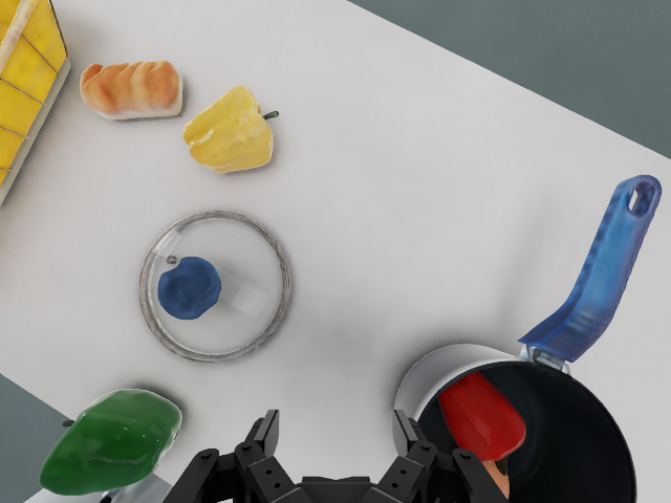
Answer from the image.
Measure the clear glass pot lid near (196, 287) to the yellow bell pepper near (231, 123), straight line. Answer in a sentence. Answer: Measured in 3D, the distance from the clear glass pot lid near (196, 287) to the yellow bell pepper near (231, 123) is 16 cm.
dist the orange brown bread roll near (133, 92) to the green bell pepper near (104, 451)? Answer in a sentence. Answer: As the crow flies, the orange brown bread roll near (133, 92) to the green bell pepper near (104, 451) is 36 cm.
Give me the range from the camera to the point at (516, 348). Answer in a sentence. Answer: The point at (516, 348) lies at roughly 29 cm from the camera.
